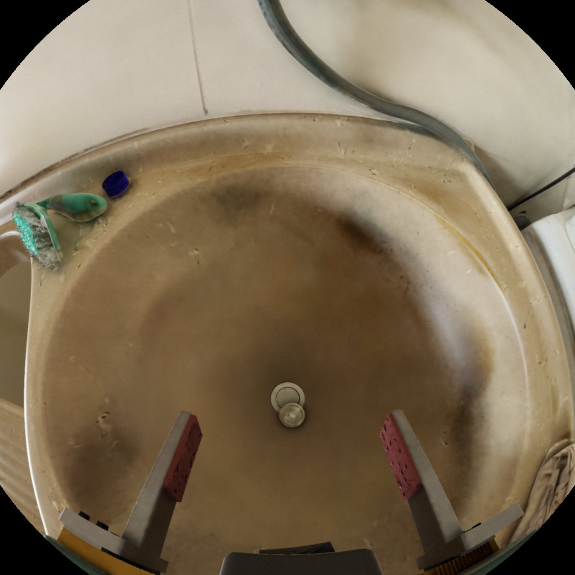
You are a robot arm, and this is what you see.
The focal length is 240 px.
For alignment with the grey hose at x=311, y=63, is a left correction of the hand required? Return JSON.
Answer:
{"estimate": false}
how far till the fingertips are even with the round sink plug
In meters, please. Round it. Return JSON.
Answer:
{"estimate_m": 0.17}
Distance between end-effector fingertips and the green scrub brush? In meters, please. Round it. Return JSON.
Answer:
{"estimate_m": 0.28}
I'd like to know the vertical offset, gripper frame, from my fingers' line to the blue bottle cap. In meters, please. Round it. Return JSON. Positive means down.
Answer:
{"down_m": -0.14}
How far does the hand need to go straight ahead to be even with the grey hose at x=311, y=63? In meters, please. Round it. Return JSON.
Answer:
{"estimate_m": 0.12}
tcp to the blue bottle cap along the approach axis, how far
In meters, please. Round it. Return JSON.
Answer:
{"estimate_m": 0.16}
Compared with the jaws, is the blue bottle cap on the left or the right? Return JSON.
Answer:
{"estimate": "left"}
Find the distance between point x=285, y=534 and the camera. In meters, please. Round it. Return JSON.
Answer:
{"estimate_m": 0.18}
